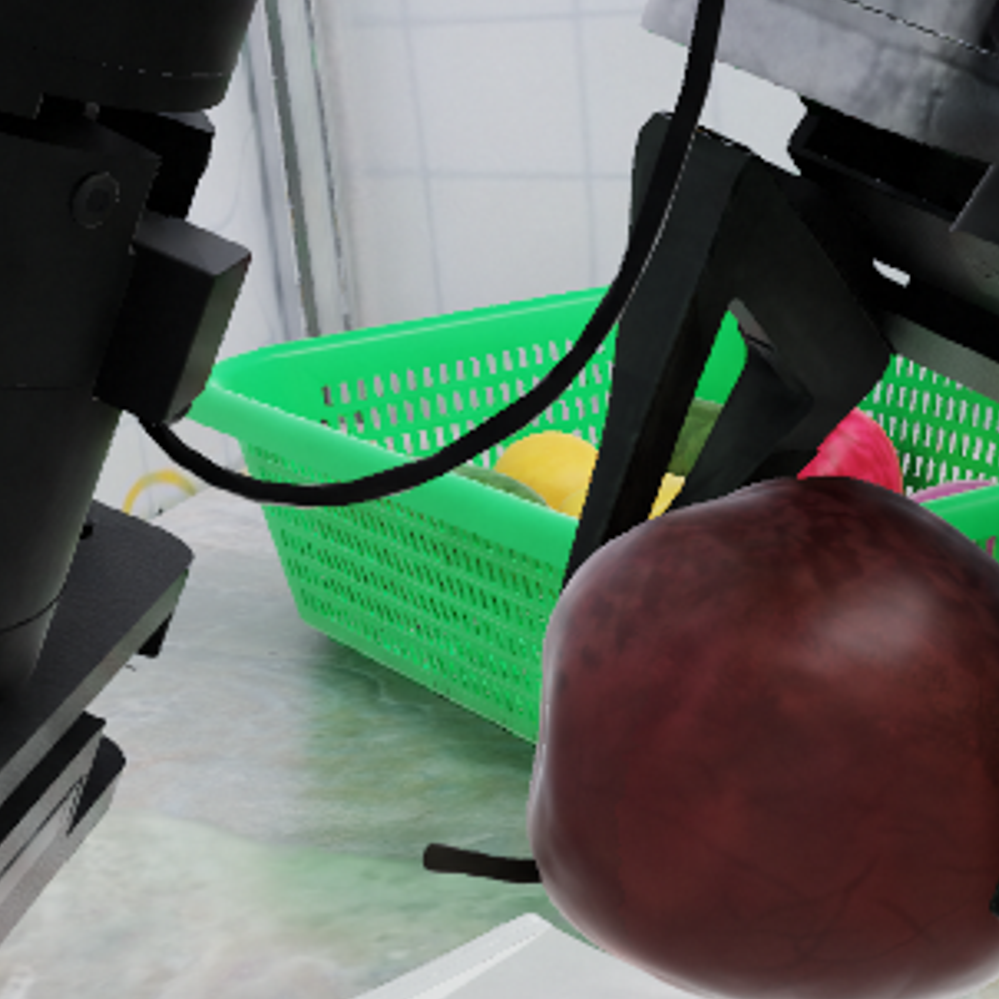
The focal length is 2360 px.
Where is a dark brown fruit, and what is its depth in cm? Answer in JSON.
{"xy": [855, 726], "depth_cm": 30.2}
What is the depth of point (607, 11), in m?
1.195
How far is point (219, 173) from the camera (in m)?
1.205
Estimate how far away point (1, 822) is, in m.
0.210
